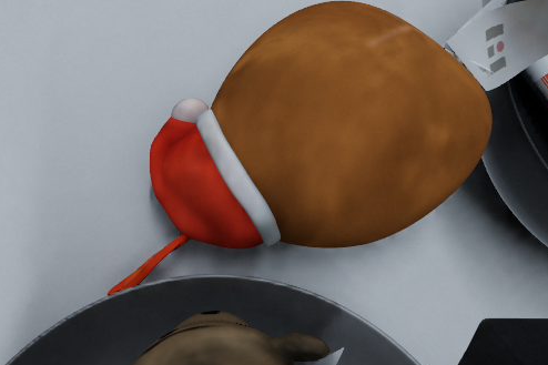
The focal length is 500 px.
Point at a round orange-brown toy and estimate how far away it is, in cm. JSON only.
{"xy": [291, 169], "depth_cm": 16.5}
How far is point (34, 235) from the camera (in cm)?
23.1
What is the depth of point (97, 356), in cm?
18.3
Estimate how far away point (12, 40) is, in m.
0.27
